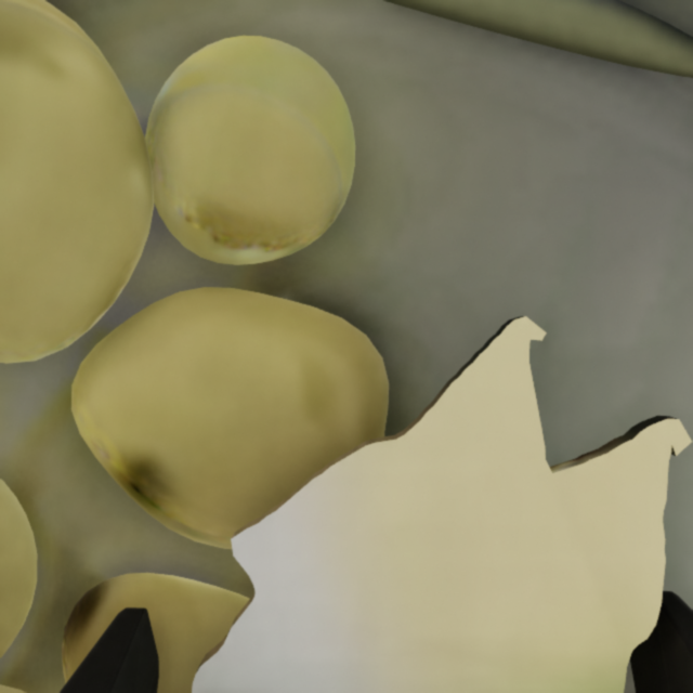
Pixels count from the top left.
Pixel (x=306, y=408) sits 0.120 metres from the camera.
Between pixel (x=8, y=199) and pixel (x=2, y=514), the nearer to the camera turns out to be pixel (x=8, y=199).
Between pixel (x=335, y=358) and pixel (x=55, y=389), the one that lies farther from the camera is pixel (x=55, y=389).
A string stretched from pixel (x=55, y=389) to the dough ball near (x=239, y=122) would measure 0.065 metres.
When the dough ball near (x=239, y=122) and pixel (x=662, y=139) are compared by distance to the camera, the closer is the dough ball near (x=239, y=122).
